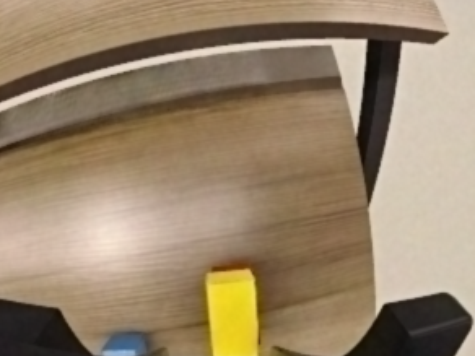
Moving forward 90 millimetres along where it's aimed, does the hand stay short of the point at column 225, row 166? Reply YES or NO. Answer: YES
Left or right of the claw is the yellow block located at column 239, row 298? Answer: Right
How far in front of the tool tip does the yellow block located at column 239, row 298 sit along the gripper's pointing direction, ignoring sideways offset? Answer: Roughly 3.4 centimetres
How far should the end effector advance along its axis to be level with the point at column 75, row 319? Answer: Roughly 6.9 centimetres
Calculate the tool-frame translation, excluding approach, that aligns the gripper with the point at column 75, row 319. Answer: 12.5 centimetres to the left, then 5.1 centimetres down
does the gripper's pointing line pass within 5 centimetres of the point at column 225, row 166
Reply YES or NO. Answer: NO
